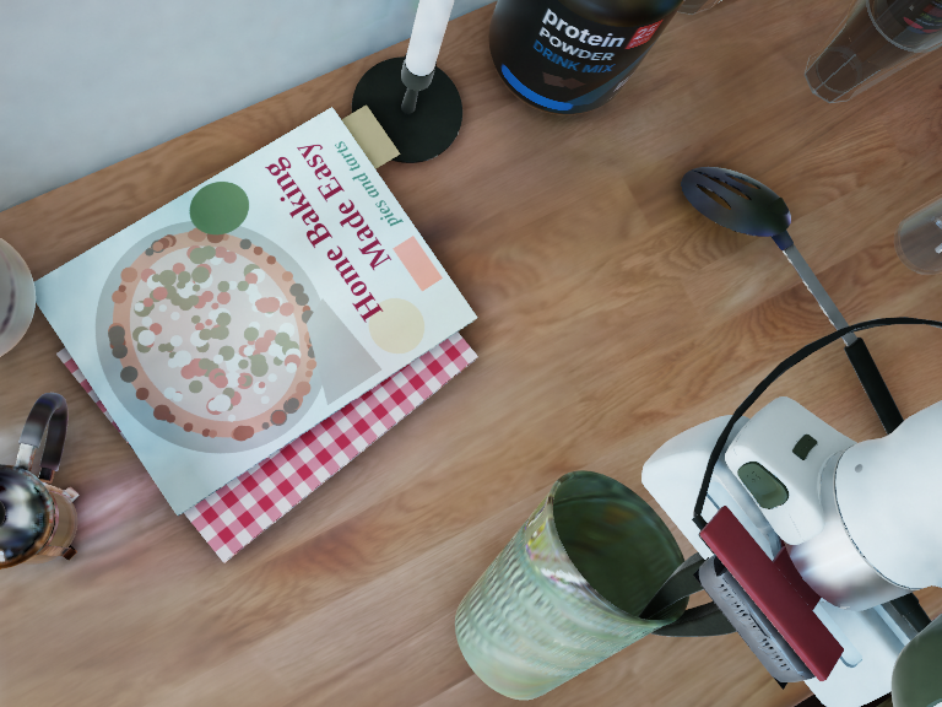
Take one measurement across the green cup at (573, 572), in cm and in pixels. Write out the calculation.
Physical size ≈ 17.5 cm
Edge pixels: (457, 638), (664, 522)
Size in the image = √((664 - 457)² + (638 - 522)²) = 237 px
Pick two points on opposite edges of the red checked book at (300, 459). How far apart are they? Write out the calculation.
Physical size ≈ 25.6 cm
Edge pixels: (203, 538), (459, 333)
Size in the image = √((459 - 203)² + (538 - 333)²) = 328 px
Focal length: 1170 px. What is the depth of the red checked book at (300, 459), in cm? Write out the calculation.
Distance from the camera = focal length × physical size / size in the image = 1170 × 25.6 / 328 = 91.3 cm
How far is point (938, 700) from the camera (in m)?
0.540
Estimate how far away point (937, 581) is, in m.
0.642
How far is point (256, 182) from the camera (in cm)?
93.4
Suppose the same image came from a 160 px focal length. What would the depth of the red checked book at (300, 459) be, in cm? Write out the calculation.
Distance from the camera = focal length × physical size / size in the image = 160 × 25.6 / 328 = 12.5 cm
